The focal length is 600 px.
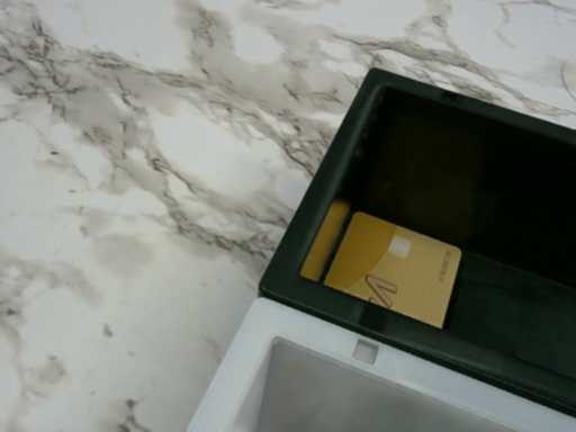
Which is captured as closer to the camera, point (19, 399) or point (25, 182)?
point (19, 399)

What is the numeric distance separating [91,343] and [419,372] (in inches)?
5.57

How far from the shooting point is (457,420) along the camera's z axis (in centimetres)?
16.4

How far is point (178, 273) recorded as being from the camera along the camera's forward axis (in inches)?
10.65

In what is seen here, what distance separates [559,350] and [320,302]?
0.468 ft

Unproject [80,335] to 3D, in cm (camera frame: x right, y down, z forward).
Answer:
(-8.5, 4.9, 24.7)

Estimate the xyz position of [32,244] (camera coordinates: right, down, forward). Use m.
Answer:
(-0.115, 0.013, 0.273)

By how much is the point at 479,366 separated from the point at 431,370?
0.01 meters

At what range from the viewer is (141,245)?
0.28 metres

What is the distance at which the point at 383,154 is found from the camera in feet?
0.88

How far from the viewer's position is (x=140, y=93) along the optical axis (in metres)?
0.34

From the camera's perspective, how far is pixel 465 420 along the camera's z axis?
162 mm

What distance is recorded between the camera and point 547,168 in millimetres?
243

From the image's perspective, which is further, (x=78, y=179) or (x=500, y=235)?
(x=78, y=179)

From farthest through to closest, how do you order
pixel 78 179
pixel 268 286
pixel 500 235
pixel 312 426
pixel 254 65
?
pixel 254 65 → pixel 78 179 → pixel 500 235 → pixel 312 426 → pixel 268 286

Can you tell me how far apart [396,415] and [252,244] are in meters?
0.13

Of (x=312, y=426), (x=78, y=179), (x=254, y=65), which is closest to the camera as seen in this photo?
(x=312, y=426)

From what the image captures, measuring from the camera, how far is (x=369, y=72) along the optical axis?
24.7cm

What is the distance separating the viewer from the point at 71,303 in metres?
0.26

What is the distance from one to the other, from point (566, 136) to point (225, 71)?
0.668ft

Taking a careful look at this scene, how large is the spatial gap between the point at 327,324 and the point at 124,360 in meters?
0.11

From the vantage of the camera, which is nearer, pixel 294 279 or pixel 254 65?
pixel 294 279

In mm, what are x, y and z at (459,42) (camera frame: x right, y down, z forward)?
(116, -118, 409)
